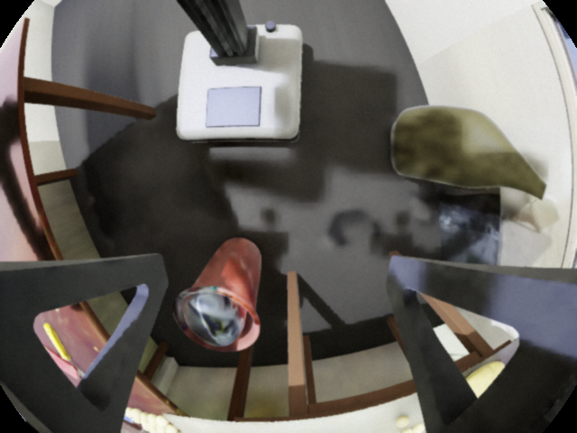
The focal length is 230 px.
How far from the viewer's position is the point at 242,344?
0.68 meters

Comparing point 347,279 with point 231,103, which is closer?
point 231,103

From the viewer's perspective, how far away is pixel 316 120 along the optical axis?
0.95m

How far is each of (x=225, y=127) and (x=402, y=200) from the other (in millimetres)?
873

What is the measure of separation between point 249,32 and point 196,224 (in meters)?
0.87

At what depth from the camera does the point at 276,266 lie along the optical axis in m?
1.13

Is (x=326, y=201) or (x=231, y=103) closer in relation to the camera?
(x=231, y=103)

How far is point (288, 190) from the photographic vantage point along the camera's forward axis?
1.03 metres

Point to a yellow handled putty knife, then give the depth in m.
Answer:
(81, 373), 0.312 m

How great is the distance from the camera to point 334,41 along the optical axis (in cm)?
84.4

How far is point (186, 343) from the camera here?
1282 mm

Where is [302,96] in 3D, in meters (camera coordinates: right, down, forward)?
(0.062, -0.530, 0.918)

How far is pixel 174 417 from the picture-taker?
1.078 ft

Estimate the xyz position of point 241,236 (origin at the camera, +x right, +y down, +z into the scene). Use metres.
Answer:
(-0.227, 0.097, 1.084)

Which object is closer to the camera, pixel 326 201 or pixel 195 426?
pixel 195 426

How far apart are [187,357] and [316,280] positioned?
1.11 metres

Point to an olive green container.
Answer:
[432,155]

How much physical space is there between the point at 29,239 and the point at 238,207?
86.1cm

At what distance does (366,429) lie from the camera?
34.4 cm
